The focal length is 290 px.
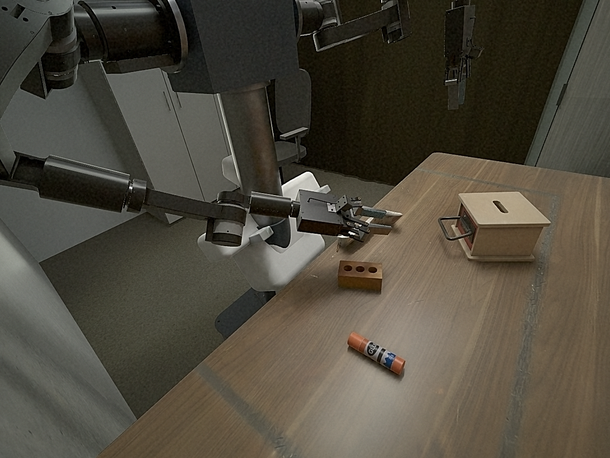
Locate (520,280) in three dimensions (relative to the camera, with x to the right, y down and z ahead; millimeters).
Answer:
(488, 117, 653)

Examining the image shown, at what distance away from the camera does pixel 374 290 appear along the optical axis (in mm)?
670

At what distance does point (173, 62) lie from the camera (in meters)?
0.61

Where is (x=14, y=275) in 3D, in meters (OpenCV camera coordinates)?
(-1.115, 0.176, 1.105)

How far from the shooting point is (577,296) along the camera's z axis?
606 millimetres

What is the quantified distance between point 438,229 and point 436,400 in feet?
1.62

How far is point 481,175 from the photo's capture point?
1087 millimetres

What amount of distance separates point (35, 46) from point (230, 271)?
1.78m

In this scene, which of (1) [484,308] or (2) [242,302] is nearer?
(1) [484,308]

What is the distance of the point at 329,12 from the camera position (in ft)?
3.02

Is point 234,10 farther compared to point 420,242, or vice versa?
point 420,242

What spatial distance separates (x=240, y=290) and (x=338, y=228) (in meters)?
1.45

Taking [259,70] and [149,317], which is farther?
[149,317]

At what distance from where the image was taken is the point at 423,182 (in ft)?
3.56

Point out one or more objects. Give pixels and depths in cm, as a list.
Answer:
- brown block [349, 274]: 66.6 cm
- wooden box [525, 227]: 65.6 cm
- orange glue stick [398, 361]: 49.9 cm

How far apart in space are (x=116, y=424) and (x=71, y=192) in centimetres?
84.7

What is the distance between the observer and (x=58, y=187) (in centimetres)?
41.7

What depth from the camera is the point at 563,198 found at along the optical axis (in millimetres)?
907
